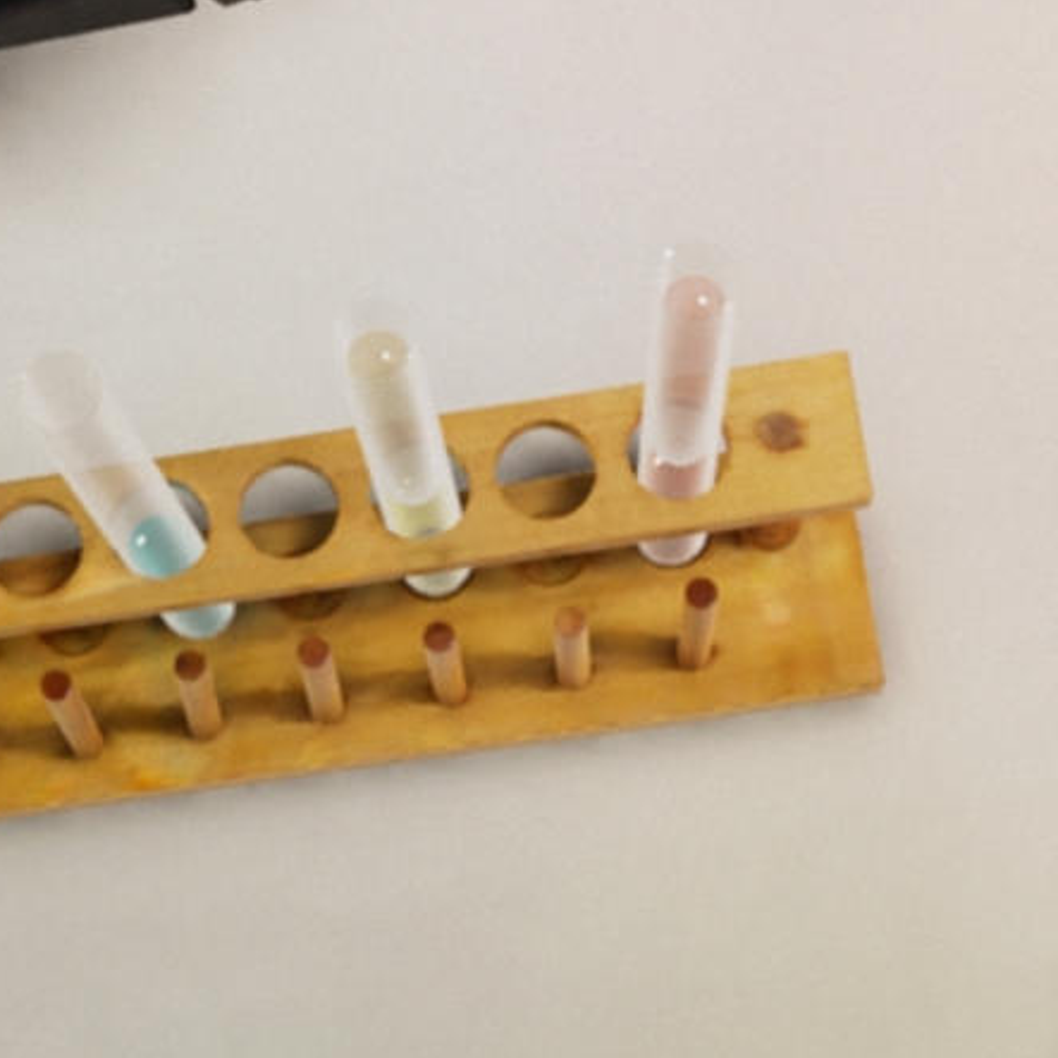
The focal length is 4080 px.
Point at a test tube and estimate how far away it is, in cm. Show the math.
Position in the image: (698, 340)
Edges: (647, 366), (727, 372)
Apparent span = √((727 - 647)² + (372 - 366)²) = 80 px
Real span ≈ 1.7 cm
Distance from the camera = focal length · real span / apparent span = 4080 · 1.7 / 80 = 86.7 cm
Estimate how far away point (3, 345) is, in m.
1.015
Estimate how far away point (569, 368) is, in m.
1.000
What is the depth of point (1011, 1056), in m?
0.954
